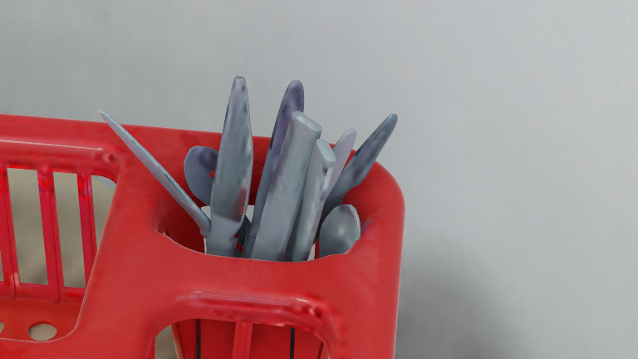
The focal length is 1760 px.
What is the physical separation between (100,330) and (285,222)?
6.9 cm

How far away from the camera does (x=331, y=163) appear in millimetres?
521

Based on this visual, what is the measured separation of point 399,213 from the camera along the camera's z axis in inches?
22.30

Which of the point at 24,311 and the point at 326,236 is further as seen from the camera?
the point at 24,311

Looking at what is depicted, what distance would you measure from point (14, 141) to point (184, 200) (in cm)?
6.5

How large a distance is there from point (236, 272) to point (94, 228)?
83 mm

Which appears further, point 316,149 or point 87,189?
point 87,189

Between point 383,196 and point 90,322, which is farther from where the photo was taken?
point 383,196

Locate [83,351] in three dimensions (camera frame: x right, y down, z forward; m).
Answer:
(-0.068, 0.049, 0.507)

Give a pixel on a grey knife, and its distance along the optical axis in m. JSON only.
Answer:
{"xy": [193, 209], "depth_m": 0.568}

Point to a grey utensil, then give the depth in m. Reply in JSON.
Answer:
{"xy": [297, 153], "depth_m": 0.534}

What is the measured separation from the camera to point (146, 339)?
51.7 centimetres

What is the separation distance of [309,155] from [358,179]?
0.04m

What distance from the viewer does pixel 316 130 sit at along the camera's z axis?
52.8 cm

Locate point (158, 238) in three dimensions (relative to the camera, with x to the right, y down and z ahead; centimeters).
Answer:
(-5.0, 1.8, 54.8)

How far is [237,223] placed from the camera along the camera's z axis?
566 mm

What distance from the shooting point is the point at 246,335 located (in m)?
0.54

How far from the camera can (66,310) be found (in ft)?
2.02

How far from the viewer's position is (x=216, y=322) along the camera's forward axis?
56.0 centimetres
